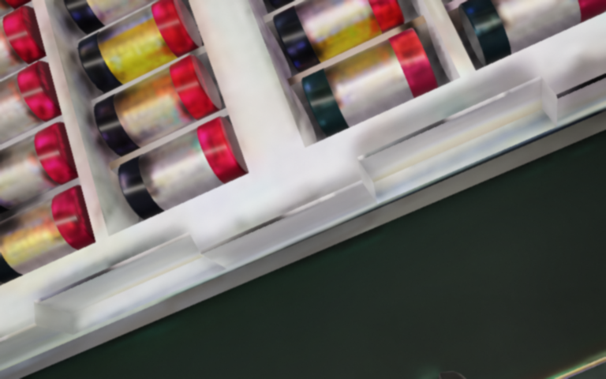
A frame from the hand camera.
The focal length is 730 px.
- Is the spot at (121, 9) more in the foreground than the spot at (584, 313)? Reply YES or NO.
- NO
- The spot at (6, 56) closer than 10 cm to the lens? Reply YES or NO.
- NO
- From the camera's point of view, how much farther is the spot at (95, 37) than the spot at (551, 262)? [cm]
- About 3.1 cm
- The spot at (264, 61) is less than 8.1 cm from camera, true? Reply YES or NO.
- NO
- So how far is the spot at (551, 262) from the spot at (584, 313)? [cm]
- About 1.5 cm
- What's the camera depth reading for the spot at (485, 240)? [cm]
- About 19.8 cm
